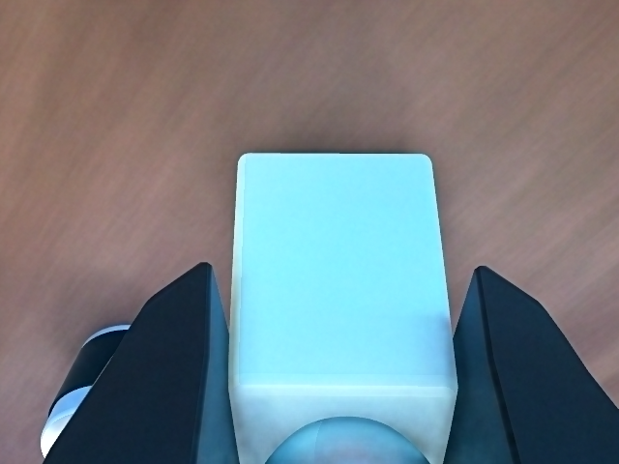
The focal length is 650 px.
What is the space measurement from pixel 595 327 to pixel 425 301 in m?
0.093

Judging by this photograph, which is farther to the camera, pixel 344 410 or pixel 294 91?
pixel 294 91

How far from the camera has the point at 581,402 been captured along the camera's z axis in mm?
68

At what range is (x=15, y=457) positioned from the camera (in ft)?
0.630

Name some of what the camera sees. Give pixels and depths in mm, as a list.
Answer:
- white shaker (380, 330): 86 mm

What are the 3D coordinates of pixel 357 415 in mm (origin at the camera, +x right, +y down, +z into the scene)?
(6, 23, 82)

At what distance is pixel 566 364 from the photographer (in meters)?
0.073

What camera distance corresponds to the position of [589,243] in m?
0.148

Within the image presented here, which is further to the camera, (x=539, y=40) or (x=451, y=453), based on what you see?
(x=539, y=40)

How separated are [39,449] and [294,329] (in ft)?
0.457

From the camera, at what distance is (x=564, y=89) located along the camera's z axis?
0.127 m

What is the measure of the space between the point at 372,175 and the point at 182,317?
2.02 inches

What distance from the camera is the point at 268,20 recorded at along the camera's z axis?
11.9 centimetres

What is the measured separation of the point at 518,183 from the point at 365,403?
7.7 cm

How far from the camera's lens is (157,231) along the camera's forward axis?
0.478ft

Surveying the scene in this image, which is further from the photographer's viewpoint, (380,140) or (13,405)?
(13,405)

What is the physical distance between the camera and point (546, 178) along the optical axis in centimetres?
13.9

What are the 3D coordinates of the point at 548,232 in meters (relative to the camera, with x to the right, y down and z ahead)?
(0.054, 0.000, 0.147)
